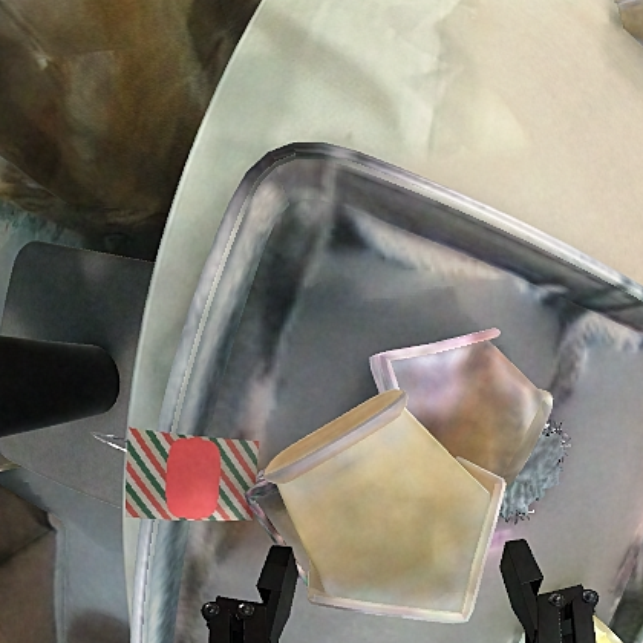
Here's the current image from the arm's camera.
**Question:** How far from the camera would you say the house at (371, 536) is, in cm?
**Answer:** The depth is 10.2 cm.

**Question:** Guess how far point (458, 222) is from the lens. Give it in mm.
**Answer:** Its depth is about 180 mm.

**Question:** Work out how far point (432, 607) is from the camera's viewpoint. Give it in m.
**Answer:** Point (432, 607) sits about 0.098 m away.

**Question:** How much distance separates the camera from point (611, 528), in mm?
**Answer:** Looks like 185 mm.

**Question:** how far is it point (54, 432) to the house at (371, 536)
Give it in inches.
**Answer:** Best guess: 30.8 in.

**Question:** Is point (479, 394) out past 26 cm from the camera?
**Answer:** No

